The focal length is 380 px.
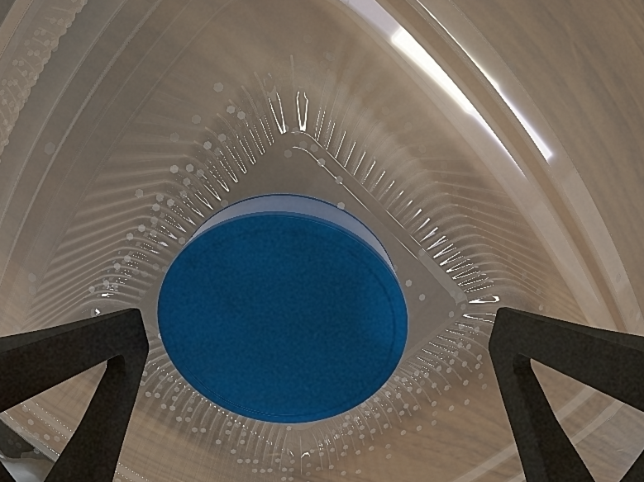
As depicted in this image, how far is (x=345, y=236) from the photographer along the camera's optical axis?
0.261 feet

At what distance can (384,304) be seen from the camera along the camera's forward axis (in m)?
0.086

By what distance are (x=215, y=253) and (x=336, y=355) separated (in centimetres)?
3.9

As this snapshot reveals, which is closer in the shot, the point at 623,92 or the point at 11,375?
the point at 11,375

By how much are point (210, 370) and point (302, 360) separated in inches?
0.99

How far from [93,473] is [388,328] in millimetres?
78

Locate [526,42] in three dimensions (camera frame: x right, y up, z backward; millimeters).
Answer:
(53, 52, -80)

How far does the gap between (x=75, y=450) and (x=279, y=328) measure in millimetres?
59

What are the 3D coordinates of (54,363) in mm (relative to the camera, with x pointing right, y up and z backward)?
(-51, -23, -56)

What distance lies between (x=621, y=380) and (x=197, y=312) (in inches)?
3.57

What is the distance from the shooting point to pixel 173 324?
88 mm

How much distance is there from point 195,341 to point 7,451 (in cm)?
19.2

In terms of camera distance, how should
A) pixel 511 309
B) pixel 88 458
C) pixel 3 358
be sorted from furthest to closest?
pixel 511 309
pixel 88 458
pixel 3 358

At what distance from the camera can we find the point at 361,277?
8.4 centimetres

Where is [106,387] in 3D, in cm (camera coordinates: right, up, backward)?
(-5.4, -3.6, -7.9)

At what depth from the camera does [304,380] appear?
3.72 inches

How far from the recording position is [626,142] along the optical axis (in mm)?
88

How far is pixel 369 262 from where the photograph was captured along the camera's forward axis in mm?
82

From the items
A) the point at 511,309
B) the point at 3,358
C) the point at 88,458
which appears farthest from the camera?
the point at 511,309

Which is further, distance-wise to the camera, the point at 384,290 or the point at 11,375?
the point at 384,290

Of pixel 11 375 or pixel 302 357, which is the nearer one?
pixel 11 375

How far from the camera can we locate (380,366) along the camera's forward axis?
0.093 m

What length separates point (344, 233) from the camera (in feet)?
0.261
